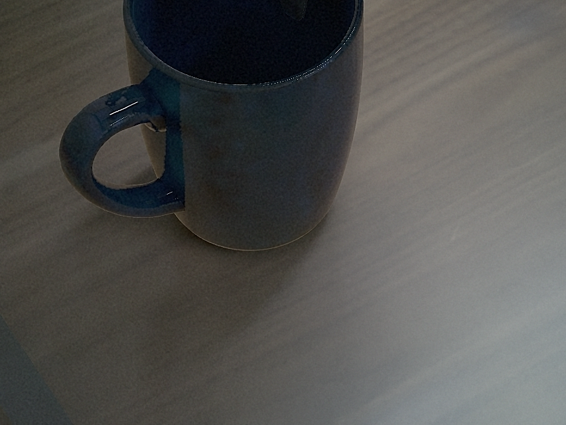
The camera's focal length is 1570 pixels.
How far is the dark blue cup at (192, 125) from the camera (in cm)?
57.2
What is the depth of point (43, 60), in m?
0.67
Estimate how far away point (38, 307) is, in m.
0.60
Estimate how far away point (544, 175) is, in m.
0.64
